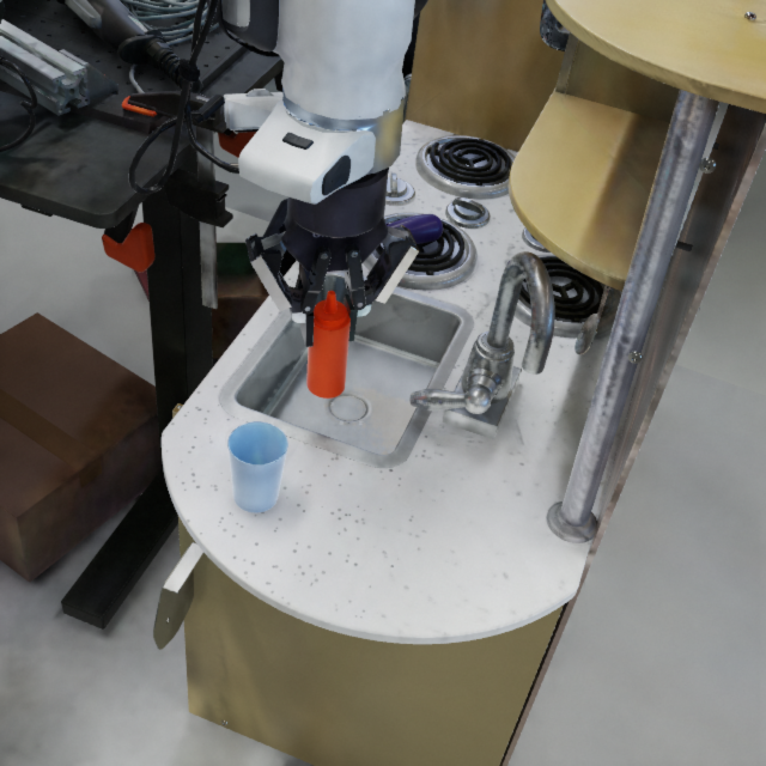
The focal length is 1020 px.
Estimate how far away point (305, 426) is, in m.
1.025
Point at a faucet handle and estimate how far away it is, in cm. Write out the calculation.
Location: (473, 400)
Edge pixels: (422, 409), (496, 389)
Apparent span = sqrt((496 - 422)^2 + (409 - 389)^2) = 77 px
Real span: about 7.0 cm
Depth = focal length * real span / apparent span = 1020 * 7.0 / 77 = 92.7 cm
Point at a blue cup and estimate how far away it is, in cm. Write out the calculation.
Location: (262, 460)
Edge pixels: (257, 421), (257, 511)
Apparent span = 511 - 421 = 90 px
Real span: about 7.6 cm
Depth = focal length * real span / apparent span = 1020 * 7.6 / 90 = 86.1 cm
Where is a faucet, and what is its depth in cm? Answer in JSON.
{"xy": [510, 280], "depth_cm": 86.9}
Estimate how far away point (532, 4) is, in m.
1.212
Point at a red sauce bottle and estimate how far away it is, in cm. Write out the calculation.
Location: (324, 378)
Edge pixels: (313, 343), (348, 346)
Apparent span = sqrt((348 - 313)^2 + (346 - 343)^2) = 35 px
Real span: about 3.0 cm
Depth = focal length * real span / apparent span = 1020 * 3.0 / 35 = 87.4 cm
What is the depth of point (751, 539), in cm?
163.8
